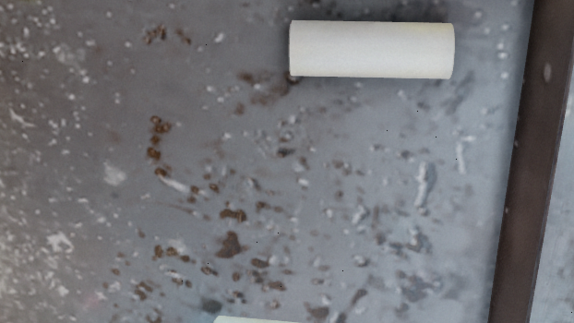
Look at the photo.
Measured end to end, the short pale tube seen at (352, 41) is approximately 6.4 cm.
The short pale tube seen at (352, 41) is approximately 2.2 cm in width.
